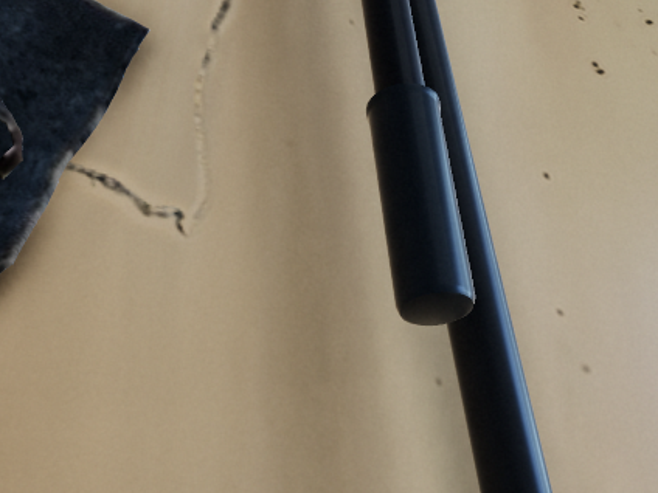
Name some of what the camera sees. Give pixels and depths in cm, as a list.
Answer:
- black stand (438, 242): 23.3 cm

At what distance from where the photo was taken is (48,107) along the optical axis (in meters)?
0.308

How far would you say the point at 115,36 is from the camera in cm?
32.5

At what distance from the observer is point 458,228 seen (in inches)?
9.44

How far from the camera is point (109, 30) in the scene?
32.6cm

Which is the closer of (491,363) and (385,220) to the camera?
(385,220)

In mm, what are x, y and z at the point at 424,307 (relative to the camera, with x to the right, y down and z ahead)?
(24, 15, 231)

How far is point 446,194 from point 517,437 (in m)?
0.077

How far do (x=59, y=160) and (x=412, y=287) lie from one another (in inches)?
5.35

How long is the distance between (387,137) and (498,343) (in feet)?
0.246

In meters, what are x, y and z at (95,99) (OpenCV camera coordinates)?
(-0.081, -0.051, 0.315)

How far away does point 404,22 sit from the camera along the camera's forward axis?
0.907ft

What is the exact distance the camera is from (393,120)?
10.00 inches

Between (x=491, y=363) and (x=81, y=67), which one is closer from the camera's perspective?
(x=491, y=363)

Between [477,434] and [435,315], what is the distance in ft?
0.186

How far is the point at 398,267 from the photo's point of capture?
23.5 cm

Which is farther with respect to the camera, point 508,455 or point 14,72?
point 14,72

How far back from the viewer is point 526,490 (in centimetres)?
26.3
